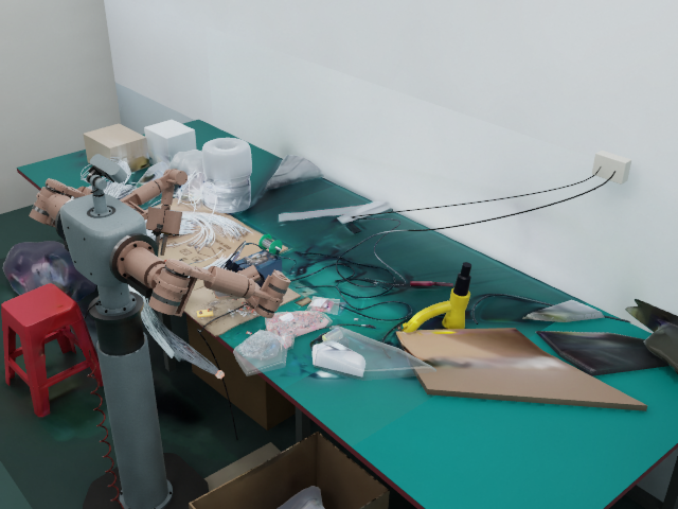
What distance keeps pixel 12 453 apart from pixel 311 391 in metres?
1.601

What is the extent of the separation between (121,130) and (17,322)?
4.073 ft

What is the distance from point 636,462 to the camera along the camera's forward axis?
242.9 cm

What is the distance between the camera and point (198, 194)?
3.909 m

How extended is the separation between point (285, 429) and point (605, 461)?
5.254ft

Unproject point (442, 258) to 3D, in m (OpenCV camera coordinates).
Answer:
(0.453, 0.016, 3.485)

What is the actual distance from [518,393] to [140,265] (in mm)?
1306

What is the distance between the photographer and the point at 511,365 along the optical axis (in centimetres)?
279.5

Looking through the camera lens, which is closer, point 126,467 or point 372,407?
point 372,407

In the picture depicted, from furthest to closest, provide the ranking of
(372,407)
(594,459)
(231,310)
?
(231,310), (372,407), (594,459)

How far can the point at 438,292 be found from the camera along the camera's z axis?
324.9 centimetres

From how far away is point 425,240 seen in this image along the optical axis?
362.4 cm

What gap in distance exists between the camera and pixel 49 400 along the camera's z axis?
12.414 feet

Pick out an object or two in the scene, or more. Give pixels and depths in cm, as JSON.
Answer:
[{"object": "clear plastic bag", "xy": [359, 362], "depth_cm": 276.2}, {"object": "red plastic stool", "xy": [41, 320], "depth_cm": 356.1}, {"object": "crumpled wrapping", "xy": [575, 311], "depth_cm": 307.8}, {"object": "cardboard sheet", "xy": [458, 360], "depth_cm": 281.8}]

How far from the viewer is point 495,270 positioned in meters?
3.396

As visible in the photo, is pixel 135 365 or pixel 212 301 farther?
pixel 212 301

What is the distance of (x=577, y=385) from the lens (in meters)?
2.704

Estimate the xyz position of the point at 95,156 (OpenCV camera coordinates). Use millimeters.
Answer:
(-781, -315, 2551)
